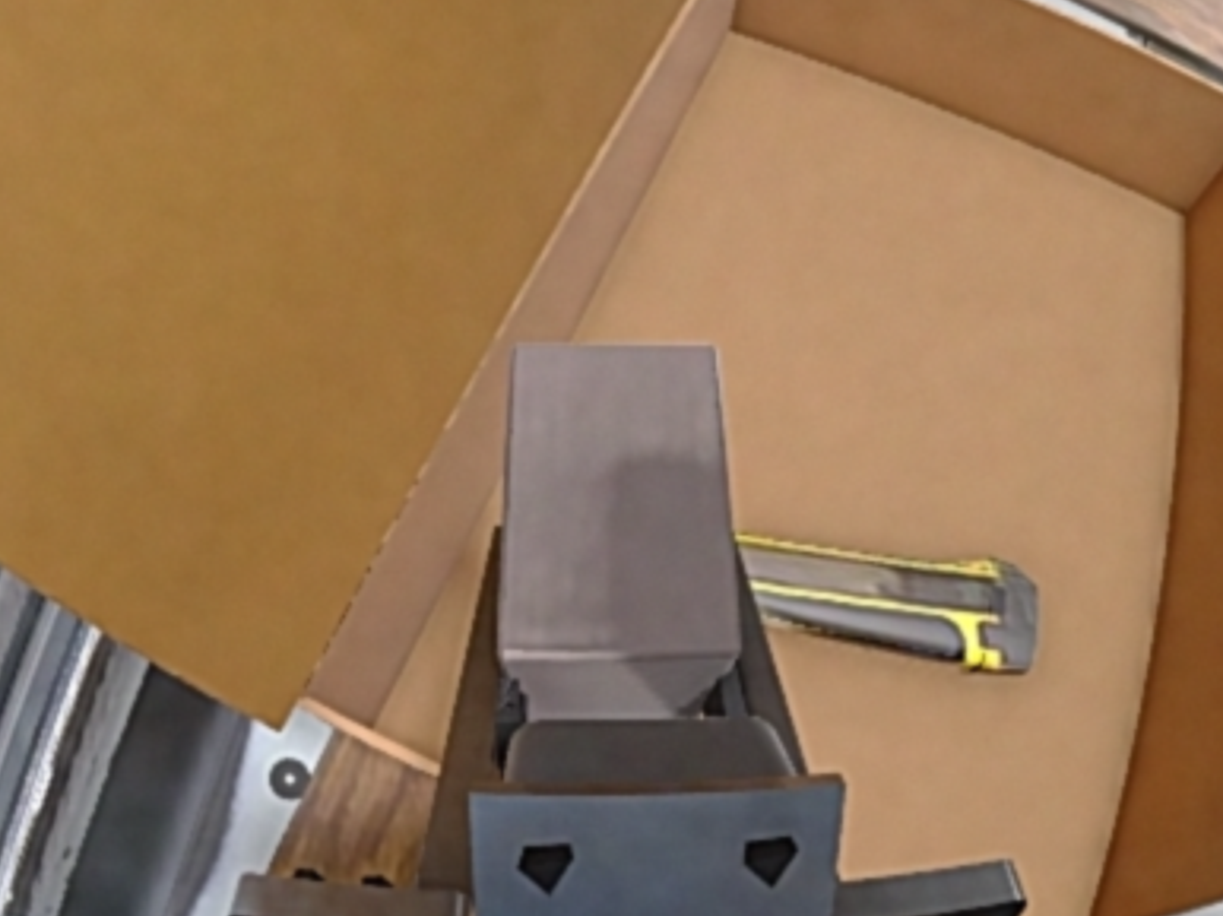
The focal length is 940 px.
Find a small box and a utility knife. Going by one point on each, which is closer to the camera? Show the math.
Small box: at (651, 565), depth ≈ 12.9 cm
Utility knife: at (948, 625), depth ≈ 28.4 cm
Compare the depths: 12.9 < 28.4
Closer to the camera: small box
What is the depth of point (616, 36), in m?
0.28
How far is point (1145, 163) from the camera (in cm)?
38.4
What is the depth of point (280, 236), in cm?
16.2
